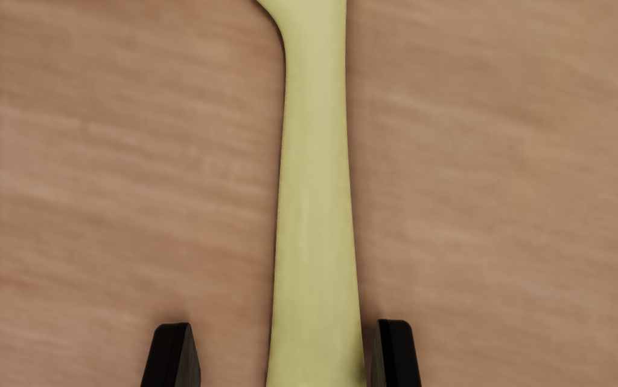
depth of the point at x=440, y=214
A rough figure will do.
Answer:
5in
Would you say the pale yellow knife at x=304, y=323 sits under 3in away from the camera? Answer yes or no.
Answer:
no
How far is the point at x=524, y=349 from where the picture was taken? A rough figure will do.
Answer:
5in
